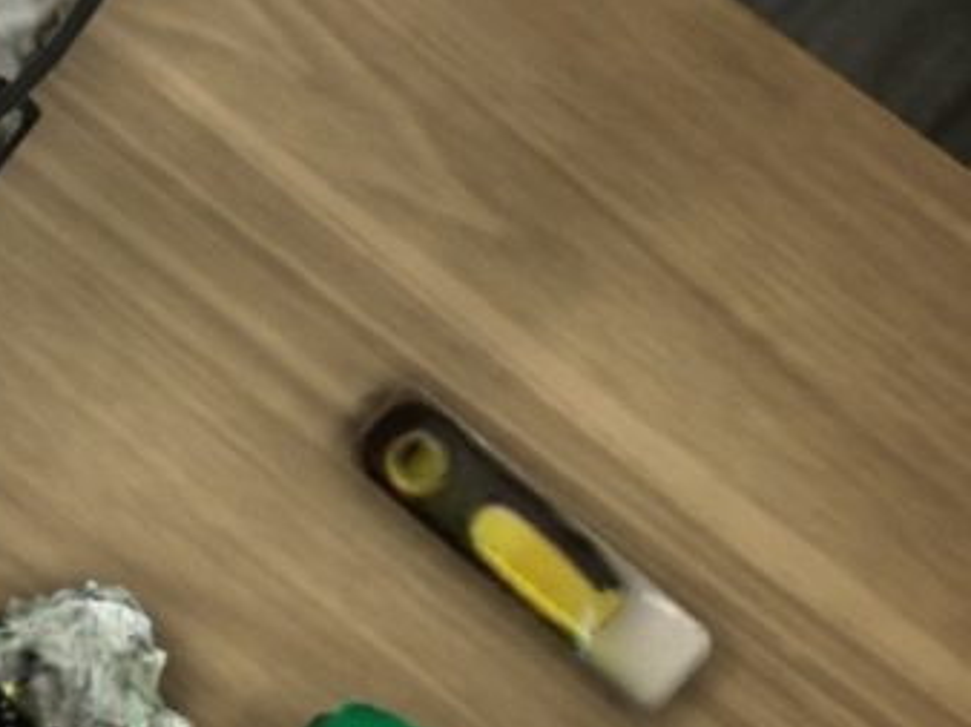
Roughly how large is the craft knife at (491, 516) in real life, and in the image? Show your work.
Physical size: about 10.6 cm
Opposite edges: (373, 416), (684, 680)
Size in pixels = sqrt((684 - 373)^2 + (680 - 416)^2) = 408 px
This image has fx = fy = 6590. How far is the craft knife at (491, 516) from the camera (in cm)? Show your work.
Distance = focal length * physical size / size in pixels = 6590 * 10.6 / 408 = 171.2 cm
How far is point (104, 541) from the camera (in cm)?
171.8
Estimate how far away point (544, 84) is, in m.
1.751
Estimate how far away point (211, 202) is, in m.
1.745
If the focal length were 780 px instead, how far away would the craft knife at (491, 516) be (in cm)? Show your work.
Distance = focal length * physical size / size in pixels = 780 * 10.6 / 408 = 20.3 cm
